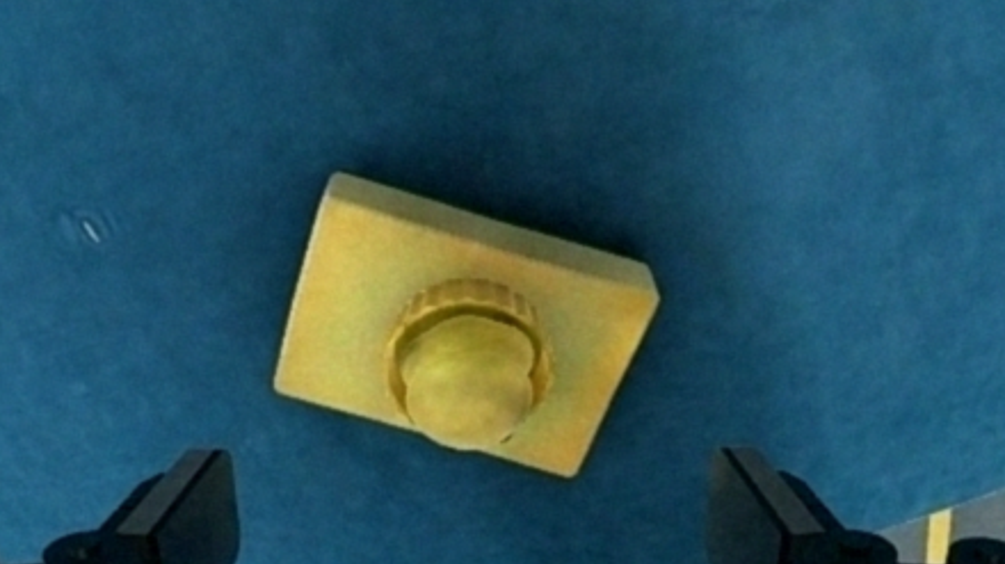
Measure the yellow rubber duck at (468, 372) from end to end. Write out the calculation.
Real size ≈ 3.5 cm
Edge pixels: (459, 317), (481, 447)
Size in the image = √((481 - 459)² + (447 - 317)²) = 132 px
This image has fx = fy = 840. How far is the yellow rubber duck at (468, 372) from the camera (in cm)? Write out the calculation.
Depth = focal length × real size / size in the image = 840 × 3.5 / 132 = 22.3 cm
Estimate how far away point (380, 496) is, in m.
0.304
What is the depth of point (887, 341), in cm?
26.7
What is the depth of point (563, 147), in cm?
23.6
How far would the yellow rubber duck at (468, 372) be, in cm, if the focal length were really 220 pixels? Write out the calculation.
Depth = focal length × real size / size in the image = 220 × 3.5 / 132 = 5.8 cm
